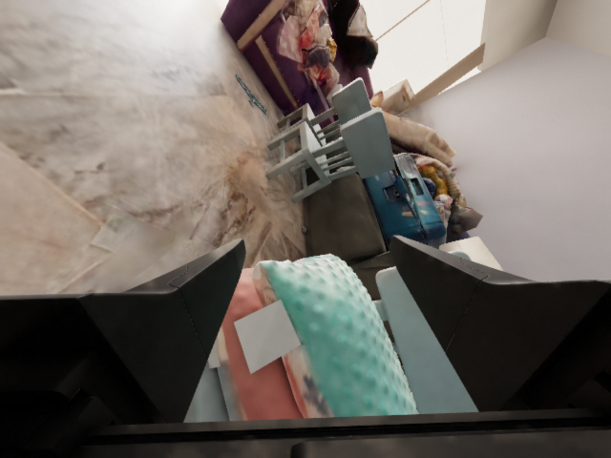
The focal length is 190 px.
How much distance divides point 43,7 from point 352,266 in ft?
4.171

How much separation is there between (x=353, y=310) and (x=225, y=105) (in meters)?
1.146

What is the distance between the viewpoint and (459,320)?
6.8 cm

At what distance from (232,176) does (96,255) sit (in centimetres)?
54.2

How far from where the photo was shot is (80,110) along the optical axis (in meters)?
0.434

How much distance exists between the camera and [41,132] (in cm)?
36.9

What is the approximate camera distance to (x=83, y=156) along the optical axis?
412 mm

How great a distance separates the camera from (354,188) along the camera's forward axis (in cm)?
118.8

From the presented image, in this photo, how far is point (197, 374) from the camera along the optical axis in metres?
0.068

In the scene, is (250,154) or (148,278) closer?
(148,278)

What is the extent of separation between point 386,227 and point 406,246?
999 mm

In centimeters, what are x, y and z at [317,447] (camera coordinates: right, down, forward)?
(0.2, 3.0, 2.5)

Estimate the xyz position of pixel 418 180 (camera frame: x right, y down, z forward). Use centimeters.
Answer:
(65.2, -27.8, 107.1)

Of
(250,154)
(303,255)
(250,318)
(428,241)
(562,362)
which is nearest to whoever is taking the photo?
(562,362)

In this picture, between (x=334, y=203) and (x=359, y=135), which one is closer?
(x=359, y=135)

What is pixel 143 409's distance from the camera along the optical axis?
0.168 ft

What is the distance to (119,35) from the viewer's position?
579 millimetres
